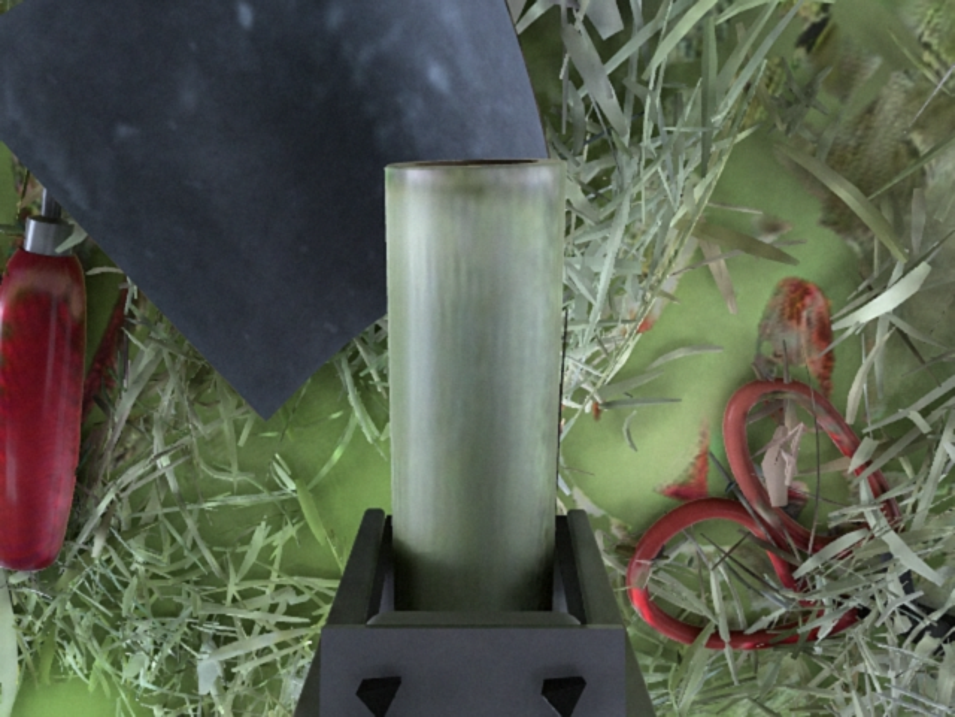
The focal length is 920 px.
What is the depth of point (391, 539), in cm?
18.3
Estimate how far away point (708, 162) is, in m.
0.24
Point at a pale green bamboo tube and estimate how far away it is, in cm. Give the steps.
Location: (446, 356)
Endpoints: (389, 385), (562, 384)
Size in the image = sqrt((562 - 389)**2 + (385 - 384)**2) = 173 px
Real size ~ 3.2 cm
Distance from the camera = focal length * real size / size in the image = 920 * 3.2 / 173 = 17.0 cm
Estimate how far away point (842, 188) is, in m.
0.25
